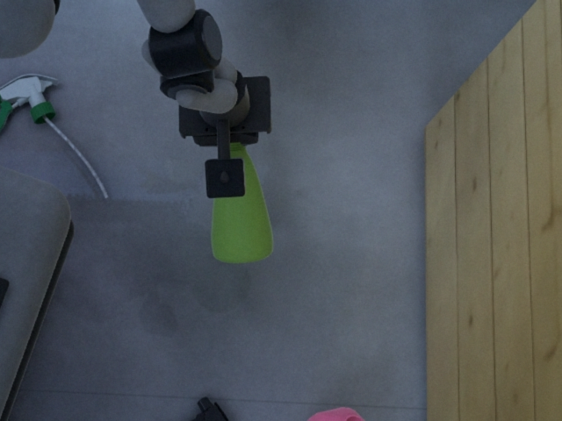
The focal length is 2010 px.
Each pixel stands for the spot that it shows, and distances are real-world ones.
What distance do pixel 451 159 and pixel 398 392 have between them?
285 millimetres

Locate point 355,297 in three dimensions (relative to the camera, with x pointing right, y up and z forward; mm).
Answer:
(89, -105, 2416)

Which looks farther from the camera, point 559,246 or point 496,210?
point 496,210

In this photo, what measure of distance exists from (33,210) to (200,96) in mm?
218

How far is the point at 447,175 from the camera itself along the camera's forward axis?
240.2 centimetres

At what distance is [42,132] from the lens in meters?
2.412

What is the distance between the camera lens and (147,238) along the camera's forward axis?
2.388 meters

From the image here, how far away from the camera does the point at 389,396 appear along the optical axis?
7.794 feet

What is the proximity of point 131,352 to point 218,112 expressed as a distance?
0.333 meters

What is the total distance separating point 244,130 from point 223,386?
32.0cm

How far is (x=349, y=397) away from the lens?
236.4 centimetres

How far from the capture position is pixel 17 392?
2.178 meters

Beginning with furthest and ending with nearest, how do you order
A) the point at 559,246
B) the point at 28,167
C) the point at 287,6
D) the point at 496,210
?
the point at 287,6, the point at 28,167, the point at 496,210, the point at 559,246

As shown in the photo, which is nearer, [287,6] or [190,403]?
[190,403]

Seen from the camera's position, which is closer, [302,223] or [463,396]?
[463,396]

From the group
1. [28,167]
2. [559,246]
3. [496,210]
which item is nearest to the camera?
[559,246]

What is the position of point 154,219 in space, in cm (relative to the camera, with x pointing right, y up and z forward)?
(-15.1, -1.1, 239.9)

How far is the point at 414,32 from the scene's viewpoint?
8.472ft

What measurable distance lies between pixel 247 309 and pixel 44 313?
0.276 metres

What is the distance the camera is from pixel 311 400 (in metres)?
2.352

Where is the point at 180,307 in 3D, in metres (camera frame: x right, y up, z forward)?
(-0.118, -0.114, 2.362)

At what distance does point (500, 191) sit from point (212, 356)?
0.393 metres

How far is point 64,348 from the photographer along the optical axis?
2.311m
